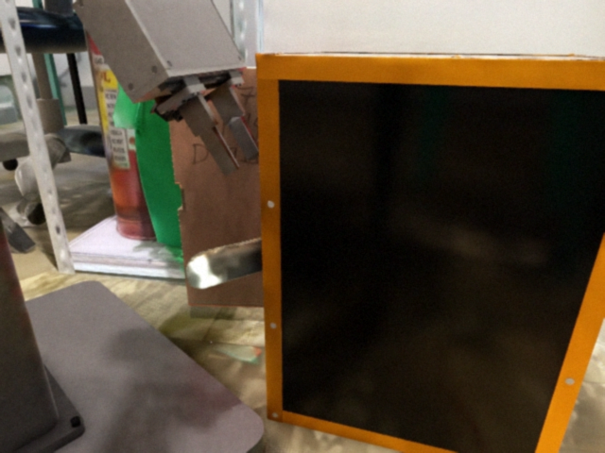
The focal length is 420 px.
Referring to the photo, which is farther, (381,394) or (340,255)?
(381,394)

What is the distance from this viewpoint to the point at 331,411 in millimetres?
482

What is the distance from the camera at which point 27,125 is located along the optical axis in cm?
73.3

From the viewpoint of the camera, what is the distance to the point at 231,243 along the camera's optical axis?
646 mm

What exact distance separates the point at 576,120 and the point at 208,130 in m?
0.291

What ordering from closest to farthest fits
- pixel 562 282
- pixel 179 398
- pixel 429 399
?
pixel 562 282 < pixel 429 399 < pixel 179 398

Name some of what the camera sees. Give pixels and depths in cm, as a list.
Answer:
- metal shelf rack [132,259]: 81.1 cm

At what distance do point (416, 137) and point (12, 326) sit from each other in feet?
1.318

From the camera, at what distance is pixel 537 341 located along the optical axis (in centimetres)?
38.1

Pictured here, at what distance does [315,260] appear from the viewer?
414 millimetres

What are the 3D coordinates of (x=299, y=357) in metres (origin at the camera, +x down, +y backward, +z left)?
(0.144, -0.466, 0.004)

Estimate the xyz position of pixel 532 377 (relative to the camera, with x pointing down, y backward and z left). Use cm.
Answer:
(14.1, -39.5, -21.5)

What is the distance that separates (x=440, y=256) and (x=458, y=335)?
0.278 feet

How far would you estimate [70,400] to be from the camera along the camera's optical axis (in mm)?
505

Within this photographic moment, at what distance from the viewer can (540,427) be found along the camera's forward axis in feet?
1.356

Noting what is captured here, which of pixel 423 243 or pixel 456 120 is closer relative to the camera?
pixel 456 120

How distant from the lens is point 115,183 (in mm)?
857

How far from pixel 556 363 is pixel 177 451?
1.257 feet
